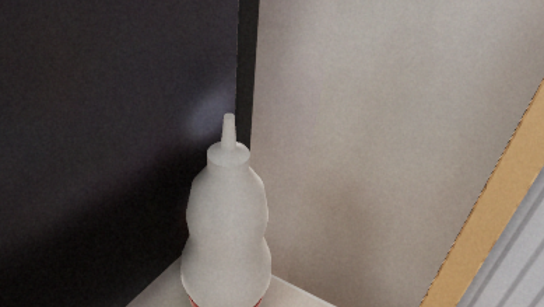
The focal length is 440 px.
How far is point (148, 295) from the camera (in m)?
0.315
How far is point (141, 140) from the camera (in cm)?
22.2
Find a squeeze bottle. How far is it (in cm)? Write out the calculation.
Position in the image: (225, 227)
Edges: (185, 219), (268, 219)
Size in the image = 268 - 185 = 83 px
Actual size ~ 4.6 cm
Depth = focal length * actual size / size in the image = 440 * 4.6 / 83 = 24.4 cm
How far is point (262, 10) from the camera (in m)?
0.351
